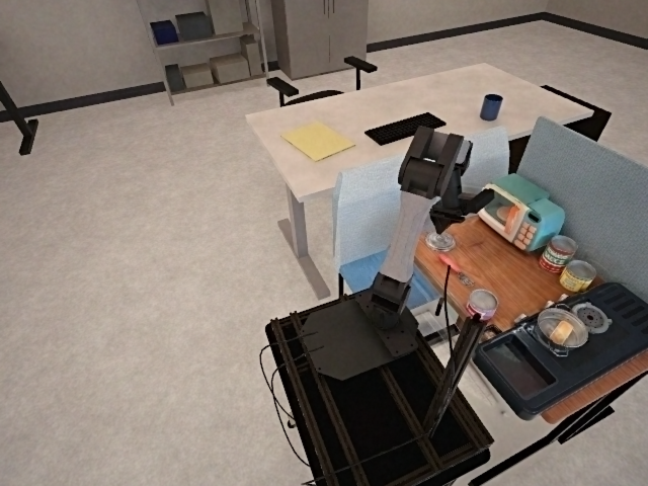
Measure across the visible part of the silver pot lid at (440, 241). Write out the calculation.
Actual span ≈ 9.1 cm
Opposite edges: (425, 240), (456, 243)
Apparent span = √((456 - 425)² + (243 - 240)²) = 31 px
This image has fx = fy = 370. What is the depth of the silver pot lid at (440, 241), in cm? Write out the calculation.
Distance = focal length × actual span / apparent span = 370 × 9.1 / 31 = 108.6 cm
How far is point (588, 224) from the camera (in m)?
1.001
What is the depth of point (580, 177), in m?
0.980
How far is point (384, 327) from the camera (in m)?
0.885
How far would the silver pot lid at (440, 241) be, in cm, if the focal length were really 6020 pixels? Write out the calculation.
Distance = focal length × actual span / apparent span = 6020 × 9.1 / 31 = 1767.2 cm
